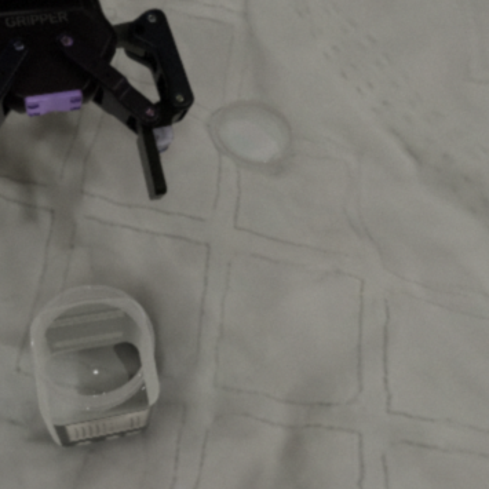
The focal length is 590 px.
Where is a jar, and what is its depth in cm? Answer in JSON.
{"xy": [95, 324], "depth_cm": 37.3}
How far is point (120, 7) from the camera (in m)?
0.55
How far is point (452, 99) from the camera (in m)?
0.54
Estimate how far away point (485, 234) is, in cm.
48.2
